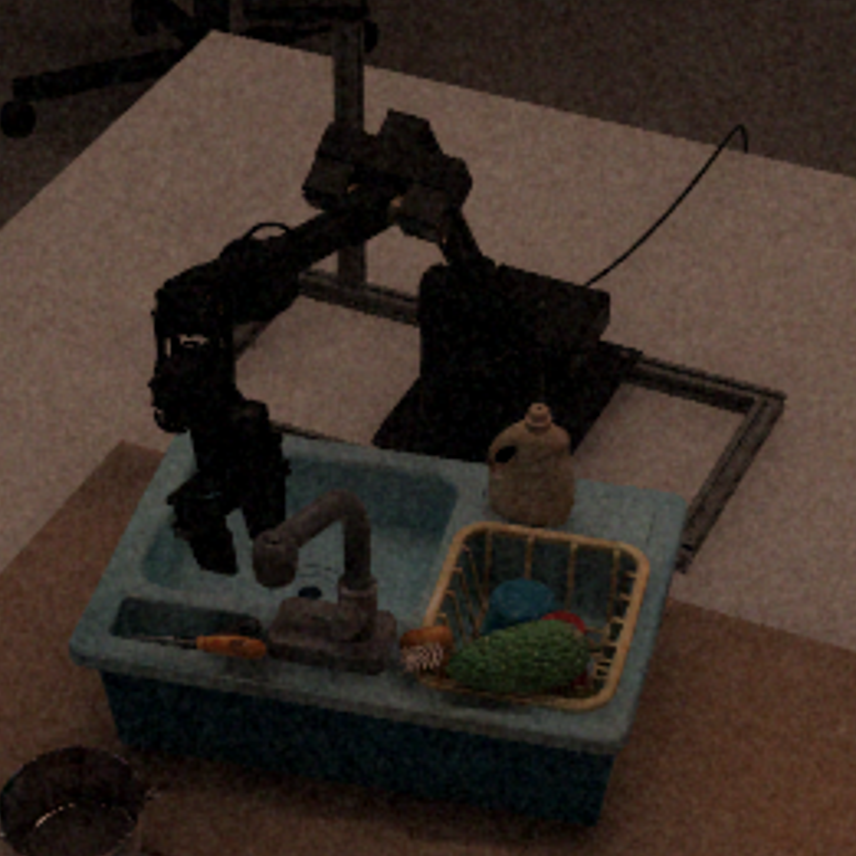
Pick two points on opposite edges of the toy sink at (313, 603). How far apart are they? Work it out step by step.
Physical size: about 39.2 cm
Opposite edges: (105, 567), (648, 662)
Size in the image = sqrt((648 - 105)^2 + (662 - 567)^2) = 551 px
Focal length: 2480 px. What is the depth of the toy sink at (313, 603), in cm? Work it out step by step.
Distance = focal length * physical size / size in the image = 2480 * 39.2 / 551 = 176.4 cm
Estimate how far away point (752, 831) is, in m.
1.724
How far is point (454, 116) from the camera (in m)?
2.437
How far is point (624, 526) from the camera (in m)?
1.789
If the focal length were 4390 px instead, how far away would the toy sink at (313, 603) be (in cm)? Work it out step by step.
Distance = focal length * physical size / size in the image = 4390 * 39.2 / 551 = 312.3 cm
